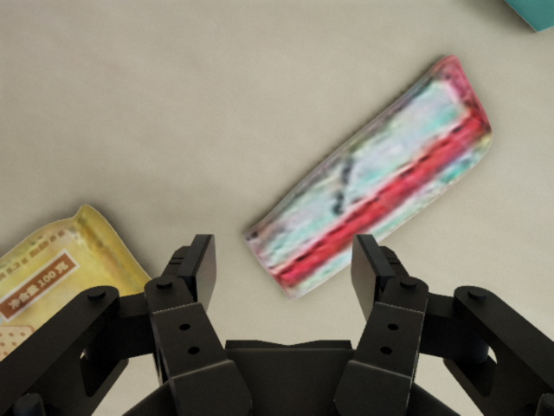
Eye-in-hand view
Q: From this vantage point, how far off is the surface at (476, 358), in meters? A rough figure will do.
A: 0.12 m
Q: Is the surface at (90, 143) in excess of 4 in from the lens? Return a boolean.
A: true
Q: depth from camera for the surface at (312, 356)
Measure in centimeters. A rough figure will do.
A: 9 cm
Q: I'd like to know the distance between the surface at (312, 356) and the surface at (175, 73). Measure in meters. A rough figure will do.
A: 0.18 m
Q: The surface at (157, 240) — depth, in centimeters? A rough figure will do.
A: 25 cm
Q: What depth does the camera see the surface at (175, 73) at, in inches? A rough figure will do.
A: 9 in
